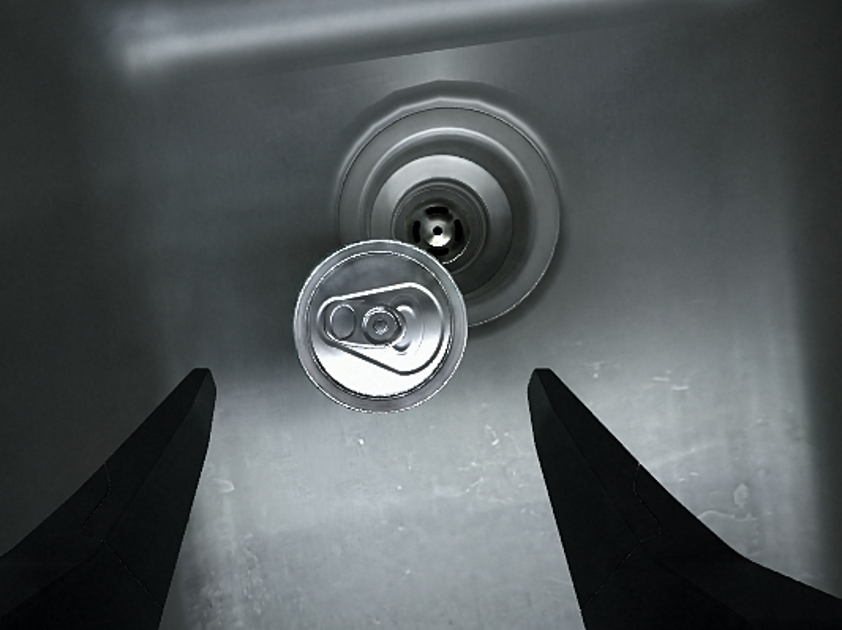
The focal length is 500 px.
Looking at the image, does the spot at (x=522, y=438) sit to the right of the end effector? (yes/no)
Yes.
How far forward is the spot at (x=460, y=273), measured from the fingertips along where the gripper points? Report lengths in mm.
140
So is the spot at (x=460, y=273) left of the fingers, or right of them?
right
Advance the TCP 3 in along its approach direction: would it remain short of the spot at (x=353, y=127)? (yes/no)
Yes.
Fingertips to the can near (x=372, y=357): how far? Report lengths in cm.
1.7
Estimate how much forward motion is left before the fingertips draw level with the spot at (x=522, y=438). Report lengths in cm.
5.6
